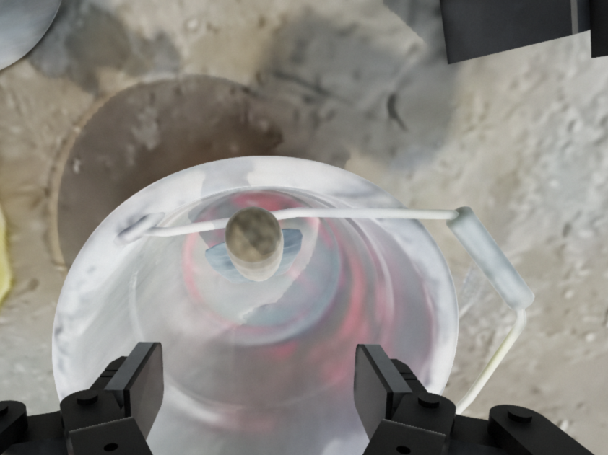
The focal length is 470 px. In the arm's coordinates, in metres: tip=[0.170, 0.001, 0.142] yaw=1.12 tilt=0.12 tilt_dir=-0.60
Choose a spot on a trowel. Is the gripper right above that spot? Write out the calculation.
Trowel: at (255, 257)
Going straight down, the gripper lands at: (263, 269)
Error right in the picture ≈ -0.004 m
Error up in the picture ≈ 0.013 m
Picture right, in the arm's axes = (cos(yaw), sin(yaw)) = (cos(1.12), sin(1.12)) = (0.436, 0.900)
Picture up, in the arm's axes = (-sin(yaw), cos(yaw)) = (-0.900, 0.436)
Move = error right · picture right + error up · picture up = -0.004 · (0.436, 0.900) + 0.013 · (-0.900, 0.436) = (-0.013, 0.002) m
Target = tip + move = (0.170, 0.001) + (-0.013, 0.002) = (0.157, 0.003) m
Length of the move = √((-0.013)² + 0.002²) = 0.013 m
Lined up (within 0.02 m)? 0.013 < 0.02, so yes
